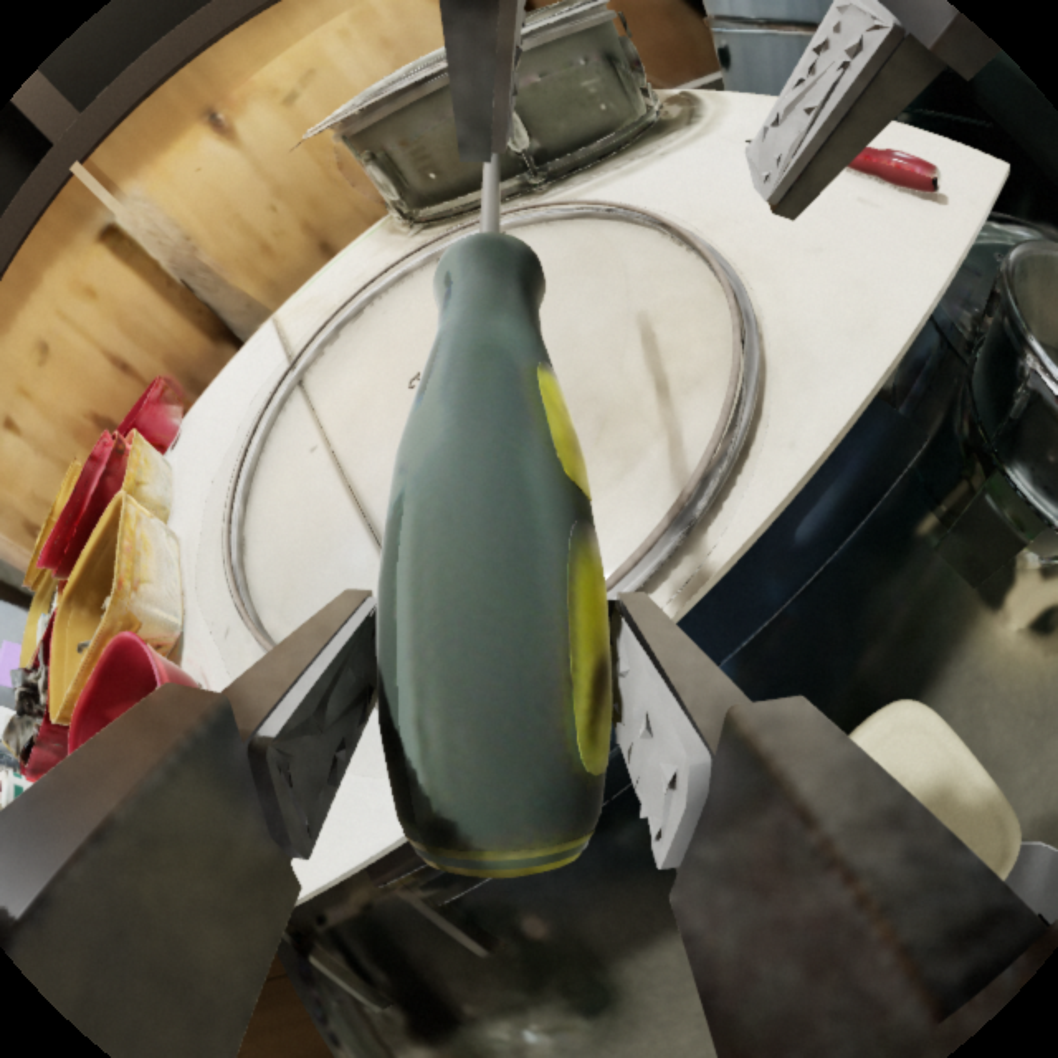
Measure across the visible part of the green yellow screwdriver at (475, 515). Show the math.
True span ≈ 2.8 cm
Edges: (385, 515), (593, 515)
Span in pixels = 593 - 385 = 208 px
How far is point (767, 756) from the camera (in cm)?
2.4
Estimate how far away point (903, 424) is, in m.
0.488
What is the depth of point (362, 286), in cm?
39.9
